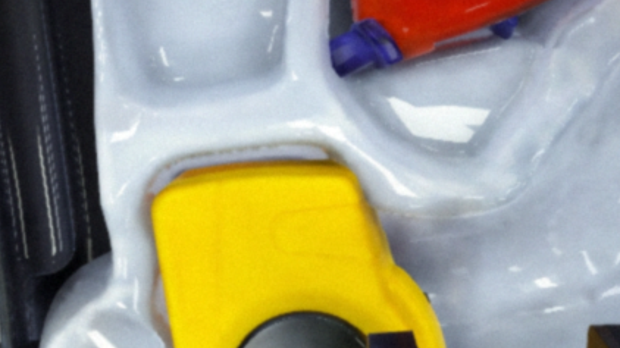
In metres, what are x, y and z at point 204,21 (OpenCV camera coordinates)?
(-0.020, -0.030, 0.208)

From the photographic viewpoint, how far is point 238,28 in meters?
0.210

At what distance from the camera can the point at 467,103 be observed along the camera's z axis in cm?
22.2

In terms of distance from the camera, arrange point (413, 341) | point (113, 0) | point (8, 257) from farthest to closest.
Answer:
point (8, 257)
point (113, 0)
point (413, 341)

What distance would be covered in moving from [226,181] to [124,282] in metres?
0.029

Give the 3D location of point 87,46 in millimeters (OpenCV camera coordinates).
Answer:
(-51, -29, 242)

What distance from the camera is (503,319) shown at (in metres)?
0.239

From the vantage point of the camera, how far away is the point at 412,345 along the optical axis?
0.158 metres

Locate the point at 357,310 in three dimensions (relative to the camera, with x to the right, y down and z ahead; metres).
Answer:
(0.009, 0.026, 0.205)

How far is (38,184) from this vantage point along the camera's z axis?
21.9 cm

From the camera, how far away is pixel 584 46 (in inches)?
8.47

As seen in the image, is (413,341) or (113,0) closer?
(413,341)

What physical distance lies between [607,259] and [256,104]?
0.091 m

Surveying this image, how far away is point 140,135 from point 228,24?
0.028 meters

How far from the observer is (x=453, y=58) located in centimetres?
22.1

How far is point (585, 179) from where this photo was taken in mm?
235

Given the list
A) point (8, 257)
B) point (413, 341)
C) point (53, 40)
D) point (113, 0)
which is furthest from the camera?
point (53, 40)

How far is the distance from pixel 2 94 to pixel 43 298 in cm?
5.2

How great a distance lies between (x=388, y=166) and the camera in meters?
0.206

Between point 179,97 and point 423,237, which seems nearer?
point 179,97

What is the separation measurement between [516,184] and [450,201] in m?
0.014

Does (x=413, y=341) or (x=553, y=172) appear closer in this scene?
(x=413, y=341)

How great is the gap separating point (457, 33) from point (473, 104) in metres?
0.018
